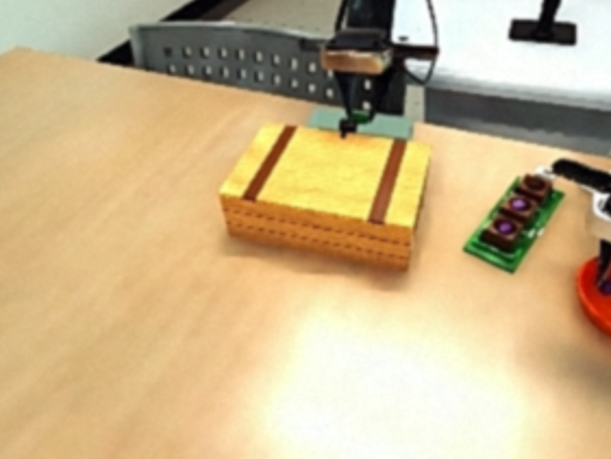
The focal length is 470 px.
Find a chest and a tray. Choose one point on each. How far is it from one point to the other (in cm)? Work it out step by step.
Chest: at (281, 194), depth ≈ 48.4 cm
Tray: at (494, 257), depth ≈ 48.1 cm
Offset in the image plane ≈ 22.7 cm
Depth offset = 48.4 - 48.1 = 0.3 cm
Total distance = sqrt(offset in the image plane^2 + depth offset^2) = sqrt(22.7^2 + 0.3^2) = 22.7 cm
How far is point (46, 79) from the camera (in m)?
0.871
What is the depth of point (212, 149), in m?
0.669
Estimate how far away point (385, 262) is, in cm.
48.1
